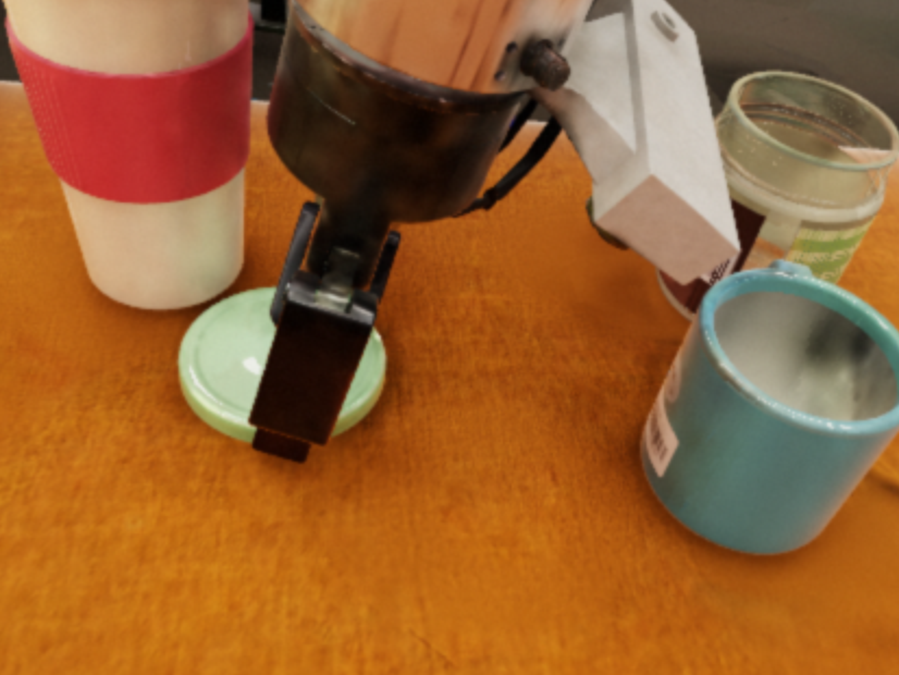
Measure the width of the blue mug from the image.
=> 8.0 cm
